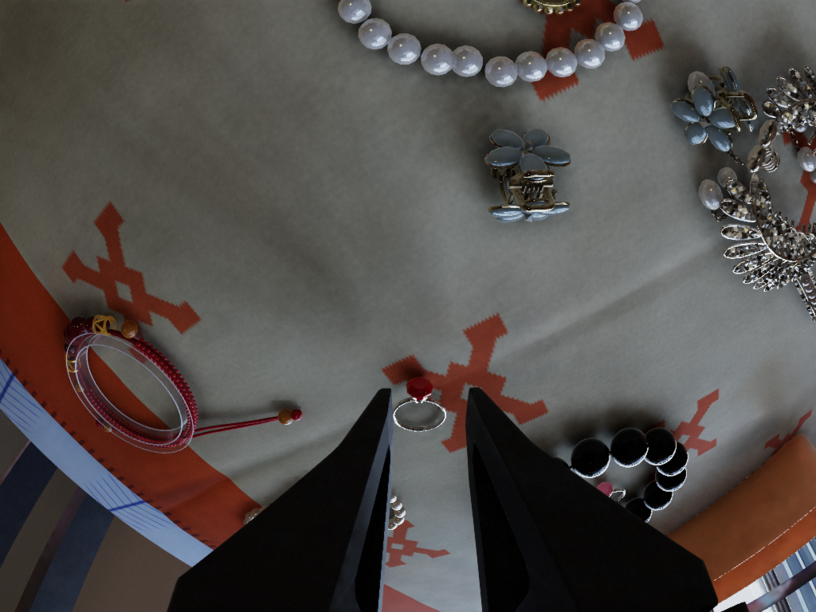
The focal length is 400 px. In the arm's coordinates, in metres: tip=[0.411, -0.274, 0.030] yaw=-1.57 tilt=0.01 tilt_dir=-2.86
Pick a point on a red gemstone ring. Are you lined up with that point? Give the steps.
Red gemstone ring: at (423, 385)
Spot straight below the gripper: (427, 367)
Offset right in the picture: about -0.001 m
Offset up in the picture: about -0.003 m
Picture right, in the arm's axes = (cos(yaw), sin(yaw)) = (cos(-1.57), sin(-1.57)) = (0.001, -1.000)
Picture up, in the arm's axes = (-sin(yaw), cos(yaw)) = (1.000, 0.001)
Move = offset right * picture right + offset up * picture up = -0.001 * (0.001, -1.000) + (-0.003) * (1.000, 0.001) = (-0.003, 0.001) m
Target = tip + move = (0.411, -0.274) + (-0.003, 0.001) = (0.408, -0.273) m
Length of the move = sqrt((-0.003)^2 + 0.001^2) = 0.003 m
Lined up (within 0.02 m)? 0.003 < 0.02, so yes
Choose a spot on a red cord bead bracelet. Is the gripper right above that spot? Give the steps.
Red cord bead bracelet: at (76, 326)
Spot straight below the gripper: (427, 367)
Offset right in the picture: about -0.123 m
Offset up in the picture: about 0.019 m
Picture right, in the arm's axes = (cos(yaw), sin(yaw)) = (cos(-1.57), sin(-1.57)) = (0.001, -1.000)
Picture up, in the arm's axes = (-sin(yaw), cos(yaw)) = (1.000, 0.001)
Move = offset right * picture right + offset up * picture up = -0.123 * (0.001, -1.000) + 0.019 * (1.000, 0.001) = (0.019, 0.123) m
Target = tip + move = (0.411, -0.274) + (0.019, 0.123) = (0.430, -0.151) m
Length of the move = sqrt(0.019^2 + 0.123^2) = 0.124 m
Lined up (within 0.02 m)? 0.124 >= 0.02, so no
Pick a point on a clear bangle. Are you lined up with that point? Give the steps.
Clear bangle: at (75, 368)
Spot straight below the gripper: (427, 367)
Offset right in the picture: about -0.134 m
Offset up in the picture: about 0.001 m
Picture right, in the arm's axes = (cos(yaw), sin(yaw)) = (cos(-1.57), sin(-1.57)) = (0.001, -1.000)
Picture up, in the arm's axes = (-sin(yaw), cos(yaw)) = (1.000, 0.001)
Move = offset right * picture right + offset up * picture up = -0.134 * (0.001, -1.000) + 0.001 * (1.000, 0.001) = (0.001, 0.134) m
Target = tip + move = (0.411, -0.274) + (0.001, 0.134) = (0.412, -0.140) m
Length of the move = sqrt(0.001^2 + 0.134^2) = 0.134 m
Lined up (within 0.02 m)? 0.134 >= 0.02, so no
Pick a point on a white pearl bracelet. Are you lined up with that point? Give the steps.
White pearl bracelet: at (500, 72)
Spot straight below the gripper: (427, 367)
Offset right in the picture: about 0.015 m
Offset up in the picture: about 0.083 m
Picture right, in the arm's axes = (cos(yaw), sin(yaw)) = (cos(-1.57), sin(-1.57)) = (0.001, -1.000)
Picture up, in the arm's axes = (-sin(yaw), cos(yaw)) = (1.000, 0.001)
Move = offset right * picture right + offset up * picture up = 0.015 * (0.001, -1.000) + 0.083 * (1.000, 0.001) = (0.083, -0.015) m
Target = tip + move = (0.411, -0.274) + (0.083, -0.015) = (0.494, -0.289) m
Length of the move = sqrt(0.083^2 + (-0.015)^2) = 0.084 m
Lined up (within 0.02 m)? 0.084 >= 0.02, so no
